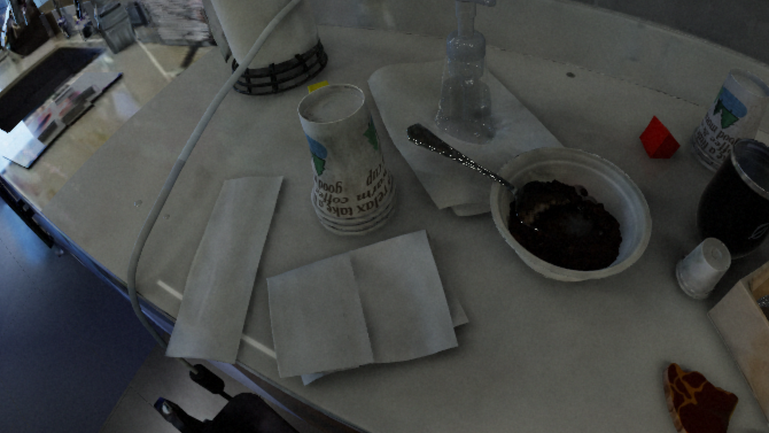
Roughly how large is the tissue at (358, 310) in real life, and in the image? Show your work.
Actual size ≈ 16.6 cm
Endpoints: (273, 335), (451, 284)
Size in the image = sqrt((451 - 273)^2 + (335 - 284)^2) = 185 px
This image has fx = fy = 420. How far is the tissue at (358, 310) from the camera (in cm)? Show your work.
Distance = focal length * actual size / size in the image = 420 * 16.6 / 185 = 37.7 cm
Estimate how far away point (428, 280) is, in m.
0.38
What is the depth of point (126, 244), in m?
0.46
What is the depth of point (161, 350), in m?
1.30
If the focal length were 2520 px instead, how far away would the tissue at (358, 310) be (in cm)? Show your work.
Distance = focal length * actual size / size in the image = 2520 * 16.6 / 185 = 226.1 cm
